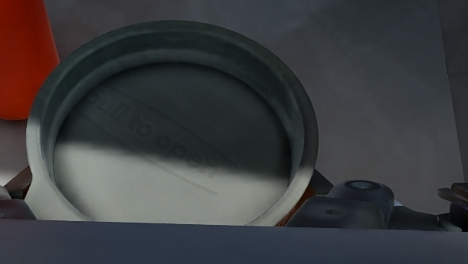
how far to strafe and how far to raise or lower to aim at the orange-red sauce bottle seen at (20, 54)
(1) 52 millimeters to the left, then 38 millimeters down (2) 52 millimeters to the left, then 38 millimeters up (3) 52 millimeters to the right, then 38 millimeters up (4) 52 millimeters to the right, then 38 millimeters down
(2)
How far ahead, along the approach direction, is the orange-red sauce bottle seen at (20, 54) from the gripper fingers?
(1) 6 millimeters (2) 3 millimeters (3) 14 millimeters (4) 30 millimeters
(4)
